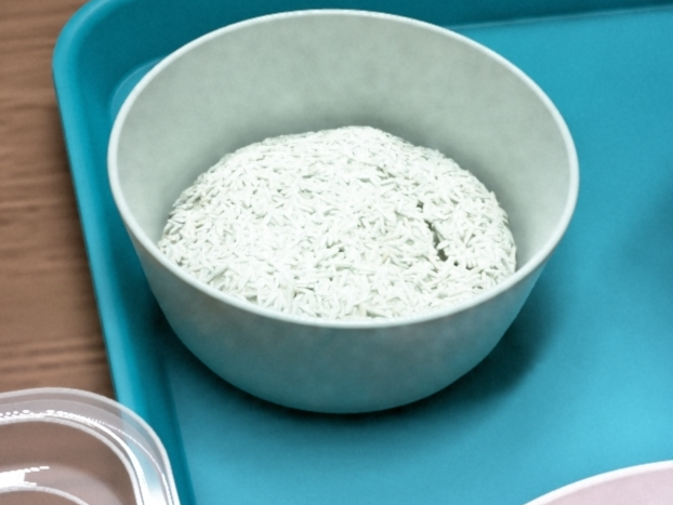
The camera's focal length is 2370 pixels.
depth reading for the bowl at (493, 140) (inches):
24.9
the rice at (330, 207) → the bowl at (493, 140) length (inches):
2.1
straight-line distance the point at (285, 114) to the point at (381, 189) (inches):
1.9
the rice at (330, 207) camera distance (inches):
23.9
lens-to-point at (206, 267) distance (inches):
23.8
